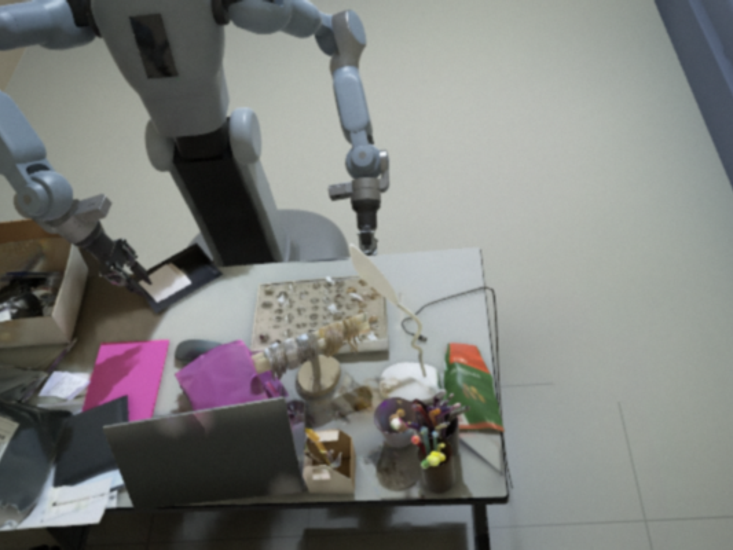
- farther from camera (the surface at [578, 208] vs the small brown open box seen at [322, 476]): surface at [578, 208]
- lens-to-dark grey shipping bag seen at [0, 454] distance (meters): 1.61
- distance from the small brown open box seen at [322, 476] to the white desk lamp seen at [416, 378] (meters): 0.31
